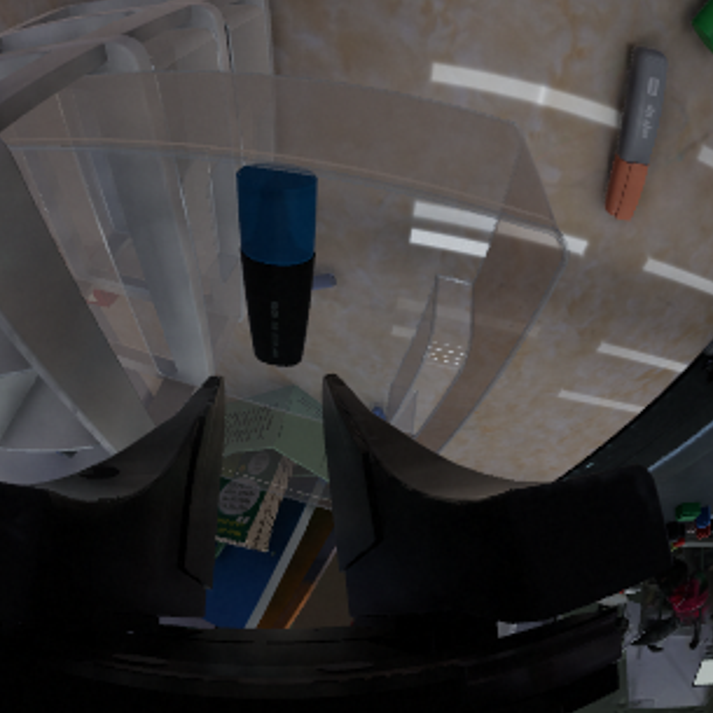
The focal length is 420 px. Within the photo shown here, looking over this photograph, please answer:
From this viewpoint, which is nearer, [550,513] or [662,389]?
[550,513]

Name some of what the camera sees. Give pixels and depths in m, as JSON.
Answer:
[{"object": "black marker", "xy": [267, 298], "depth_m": 0.158}]

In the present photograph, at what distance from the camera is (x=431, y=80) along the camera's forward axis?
0.212 meters

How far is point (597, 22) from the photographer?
157 millimetres

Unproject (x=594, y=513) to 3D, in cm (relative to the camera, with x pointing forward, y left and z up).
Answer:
(3.7, -2.5, -1.6)

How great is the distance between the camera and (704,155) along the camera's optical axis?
19.7 centimetres

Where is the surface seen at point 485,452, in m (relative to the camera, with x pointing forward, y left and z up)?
(0.581, -0.188, -0.137)

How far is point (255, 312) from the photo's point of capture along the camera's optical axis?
16.8cm

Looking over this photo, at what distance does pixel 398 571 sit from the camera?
67 millimetres

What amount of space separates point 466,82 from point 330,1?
3.61 inches

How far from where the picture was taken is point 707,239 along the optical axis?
0.803 ft

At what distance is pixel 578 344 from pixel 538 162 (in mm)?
194

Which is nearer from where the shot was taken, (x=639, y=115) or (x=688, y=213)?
(x=639, y=115)

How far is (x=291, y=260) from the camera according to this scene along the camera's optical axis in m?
0.140

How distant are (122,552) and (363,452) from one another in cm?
5.3

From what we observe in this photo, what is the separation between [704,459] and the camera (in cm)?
48.6

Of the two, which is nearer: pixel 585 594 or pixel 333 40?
pixel 585 594

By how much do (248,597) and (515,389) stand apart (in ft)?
1.274
